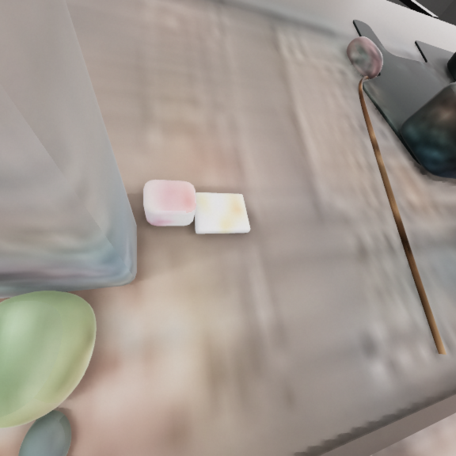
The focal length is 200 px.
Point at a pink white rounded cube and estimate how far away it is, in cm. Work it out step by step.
Location: (179, 205)
Endpoints: (143, 202), (196, 202)
Apparent size = 196 - 143 = 53 px
Real size: about 3.6 cm
Distance from the camera = focal length * real size / apparent size = 200 * 3.6 / 53 = 13.6 cm
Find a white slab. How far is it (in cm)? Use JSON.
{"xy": [215, 207], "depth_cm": 16.6}
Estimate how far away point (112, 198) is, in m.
0.079
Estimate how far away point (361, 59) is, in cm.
36.7
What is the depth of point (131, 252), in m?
0.119
